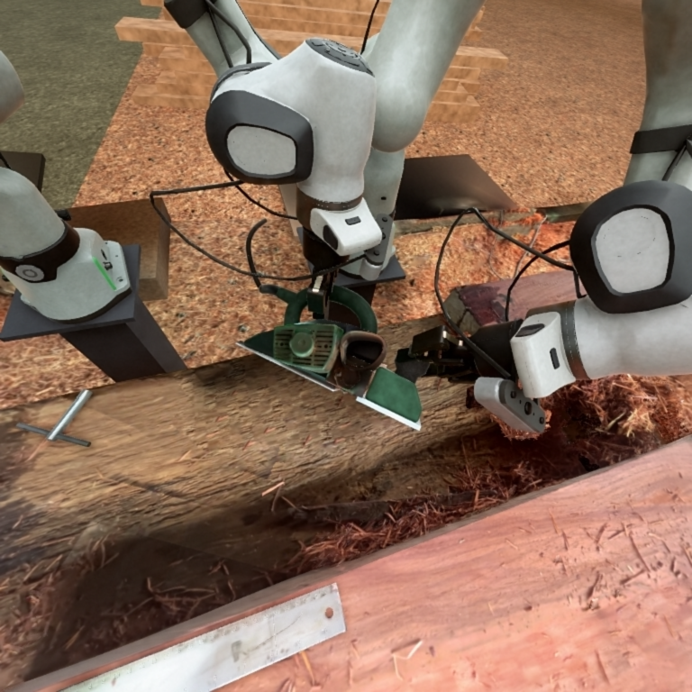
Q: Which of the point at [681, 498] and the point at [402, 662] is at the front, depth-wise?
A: The point at [402, 662], it seems.
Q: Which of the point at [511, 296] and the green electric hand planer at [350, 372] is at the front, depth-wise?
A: The green electric hand planer at [350, 372], it seems.
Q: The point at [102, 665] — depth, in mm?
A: 316 mm, roughly.
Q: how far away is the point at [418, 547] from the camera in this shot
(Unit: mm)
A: Roughly 396 mm from the viewpoint.
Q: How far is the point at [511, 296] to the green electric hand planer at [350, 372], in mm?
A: I get 425 mm.
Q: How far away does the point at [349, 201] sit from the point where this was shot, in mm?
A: Approximately 384 mm.
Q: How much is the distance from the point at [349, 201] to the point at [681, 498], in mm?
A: Just about 644 mm.
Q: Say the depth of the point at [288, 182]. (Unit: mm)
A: Estimated at 356 mm.
